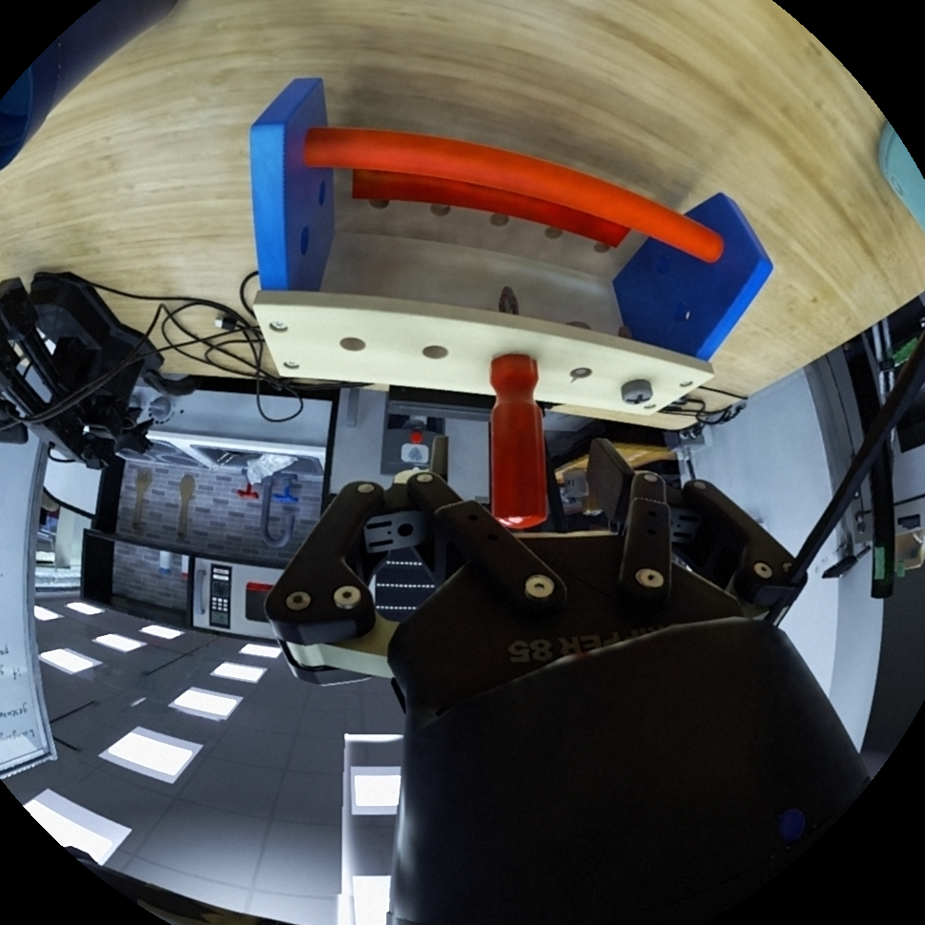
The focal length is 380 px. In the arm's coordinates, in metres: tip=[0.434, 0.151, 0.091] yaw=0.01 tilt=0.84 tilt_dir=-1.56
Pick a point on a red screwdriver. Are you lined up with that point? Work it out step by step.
Red screwdriver: at (520, 370)
Going straight down, the gripper lands at: (513, 360)
Error right in the picture ≈ 0.001 m
Error up in the picture ≈ 0.006 m, after correcting for the viewing angle (in raw pixels, the point is below the landing spot)
Picture right, in the arm's axes = (cos(yaw), sin(yaw)) = (cos(0.01), sin(0.01)) = (1.000, 0.010)
Picture up, in the arm's axes = (-sin(yaw), cos(yaw)) = (-0.010, 1.000)
Move = error right * picture right + error up * picture up = 0.001 * (1.000, 0.010) + 0.006 * (-0.010, 1.000) = (0.001, 0.006) m
Target = tip + move = (0.434, 0.151) + (0.001, 0.006) = (0.435, 0.157) m
Distance to move = sqrt(0.001^2 + 0.006^2) = 0.006 m
Lined up (within 0.02 m)? 0.006 < 0.02, so yes
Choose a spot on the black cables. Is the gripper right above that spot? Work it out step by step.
Black cables: at (181, 329)
Going straight down, the gripper lands at: (513, 360)
Error right in the picture ≈ -0.326 m
Error up in the picture ≈ -0.117 m, after correcting for the viewing angle (in raw pixels, the point is above the landing spot)
Picture right, in the arm's axes = (cos(yaw), sin(yaw)) = (cos(0.01), sin(0.01)) = (1.000, 0.010)
Picture up, in the arm's axes = (-sin(yaw), cos(yaw)) = (-0.010, 1.000)
Move = error right * picture right + error up * picture up = -0.326 * (1.000, 0.010) + (-0.117) * (-0.010, 1.000) = (-0.325, -0.120) m
Target = tip + move = (0.434, 0.151) + (-0.325, -0.120) = (0.109, 0.031) m
Distance to move = sqrt((-0.325)^2 + (-0.120)^2) = 0.346 m
Lined up (within 0.02 m)? 0.346 >= 0.02, so no
